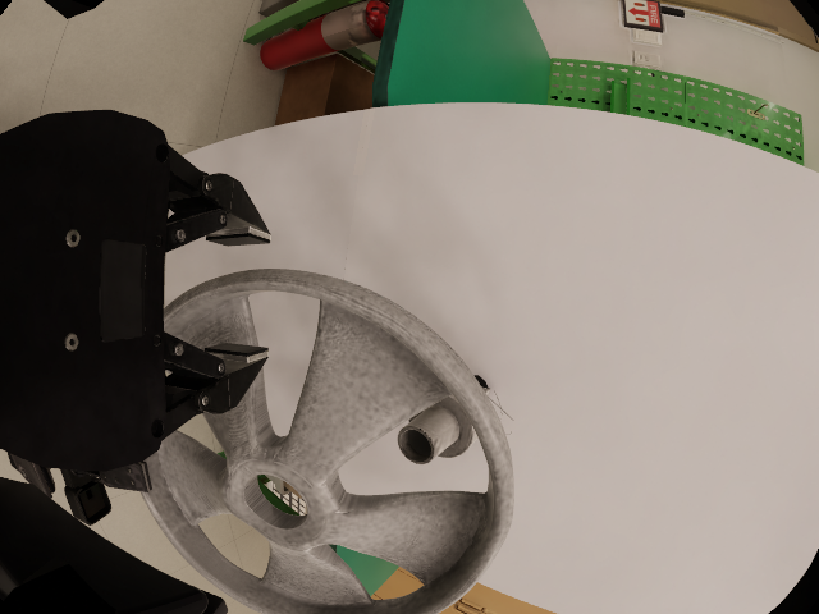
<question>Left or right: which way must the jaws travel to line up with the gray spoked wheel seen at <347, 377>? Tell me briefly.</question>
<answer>Hmm, right.</answer>
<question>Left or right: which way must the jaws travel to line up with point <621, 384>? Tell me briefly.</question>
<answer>Hmm, right.</answer>
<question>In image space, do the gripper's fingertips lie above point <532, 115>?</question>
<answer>No.</answer>
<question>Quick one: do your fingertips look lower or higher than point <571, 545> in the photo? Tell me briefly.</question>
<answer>The fingertips are higher in the photo.</answer>
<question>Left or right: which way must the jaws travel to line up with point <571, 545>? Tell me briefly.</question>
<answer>Hmm, right.</answer>
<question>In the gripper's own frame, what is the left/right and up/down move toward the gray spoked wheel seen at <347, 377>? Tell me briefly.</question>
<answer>You'd move 0.04 metres right and 0.05 metres down.</answer>
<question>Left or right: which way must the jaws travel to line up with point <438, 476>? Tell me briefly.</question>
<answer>Hmm, right.</answer>
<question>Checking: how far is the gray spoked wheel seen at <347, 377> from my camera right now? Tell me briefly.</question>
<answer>Around 0.20 metres.</answer>
